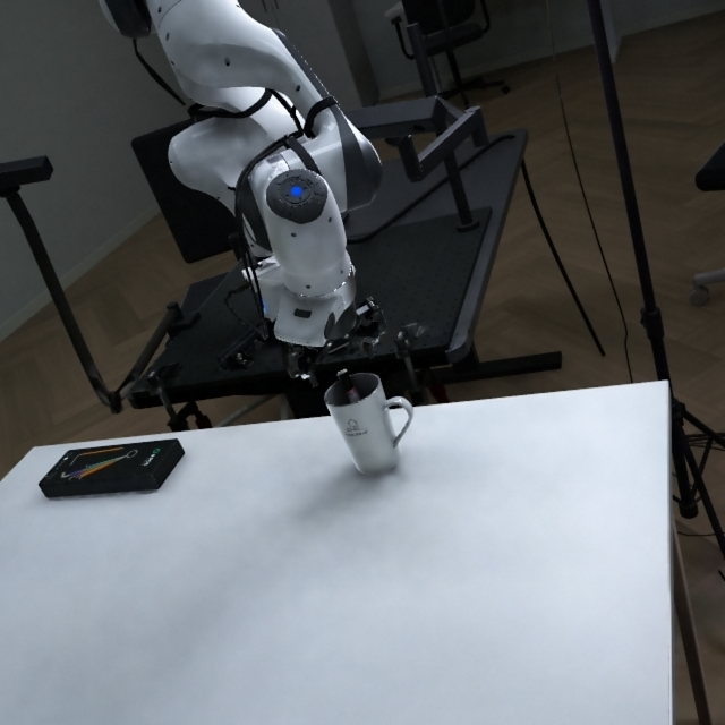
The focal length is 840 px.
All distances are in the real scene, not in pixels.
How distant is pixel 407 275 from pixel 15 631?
0.947 metres

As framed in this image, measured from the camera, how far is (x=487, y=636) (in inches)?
35.16

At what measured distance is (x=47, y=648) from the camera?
3.646 feet

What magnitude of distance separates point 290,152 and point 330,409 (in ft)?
1.180

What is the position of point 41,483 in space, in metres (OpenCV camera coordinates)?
(-0.556, 0.209, 1.454)

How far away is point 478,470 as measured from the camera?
1.143 meters

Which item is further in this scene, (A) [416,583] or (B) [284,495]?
(B) [284,495]

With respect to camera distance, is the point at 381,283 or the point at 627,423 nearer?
the point at 627,423

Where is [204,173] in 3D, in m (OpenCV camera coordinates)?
(-0.269, -0.321, 1.429)

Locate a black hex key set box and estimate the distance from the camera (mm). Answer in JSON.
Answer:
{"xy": [150, 466], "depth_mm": 1380}

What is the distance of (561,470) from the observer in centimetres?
108.8

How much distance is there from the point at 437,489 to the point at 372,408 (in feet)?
0.467

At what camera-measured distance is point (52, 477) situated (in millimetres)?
1456

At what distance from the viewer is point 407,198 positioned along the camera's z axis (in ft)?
7.032

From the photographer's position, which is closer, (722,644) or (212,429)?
(212,429)

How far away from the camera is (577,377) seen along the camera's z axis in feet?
8.445

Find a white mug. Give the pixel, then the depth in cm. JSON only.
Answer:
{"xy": [367, 435], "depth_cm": 117.5}

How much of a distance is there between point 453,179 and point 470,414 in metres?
0.659

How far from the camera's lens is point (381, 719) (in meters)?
0.845
